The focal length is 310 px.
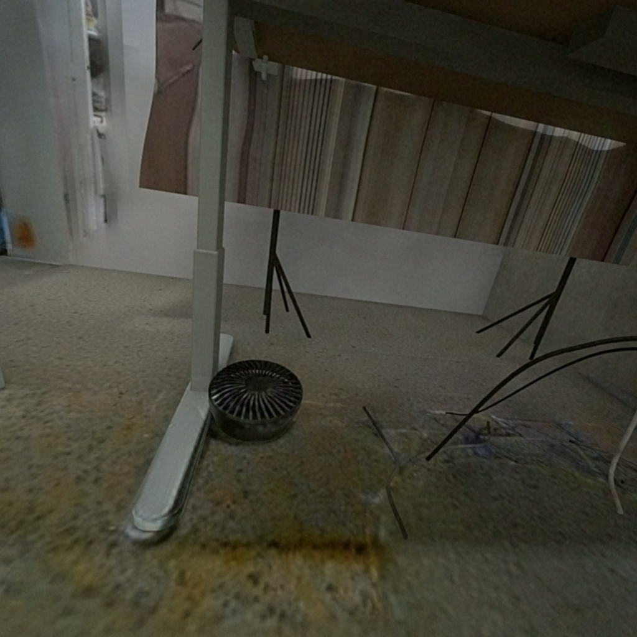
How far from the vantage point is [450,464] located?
67.4 centimetres

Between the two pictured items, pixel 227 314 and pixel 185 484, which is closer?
pixel 185 484

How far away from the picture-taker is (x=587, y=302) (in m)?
1.316

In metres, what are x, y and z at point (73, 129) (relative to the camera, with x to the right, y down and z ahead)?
(-1.118, -0.862, 1.427)

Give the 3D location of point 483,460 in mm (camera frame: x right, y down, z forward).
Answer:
(370, 320, 704)

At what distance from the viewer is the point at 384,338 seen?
52.27 inches

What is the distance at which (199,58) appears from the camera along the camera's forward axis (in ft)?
2.600

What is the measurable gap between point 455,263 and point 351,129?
3.887 feet

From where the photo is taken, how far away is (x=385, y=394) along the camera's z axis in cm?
90.6

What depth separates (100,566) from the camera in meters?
0.402

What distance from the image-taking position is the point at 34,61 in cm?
133.0

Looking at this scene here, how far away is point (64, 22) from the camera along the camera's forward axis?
4.255ft

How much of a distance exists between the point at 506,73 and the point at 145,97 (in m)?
1.504

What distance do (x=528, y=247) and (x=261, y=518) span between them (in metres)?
1.168

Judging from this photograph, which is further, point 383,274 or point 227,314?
point 383,274

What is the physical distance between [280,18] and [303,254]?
121.0 centimetres

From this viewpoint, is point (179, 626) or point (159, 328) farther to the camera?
point (159, 328)
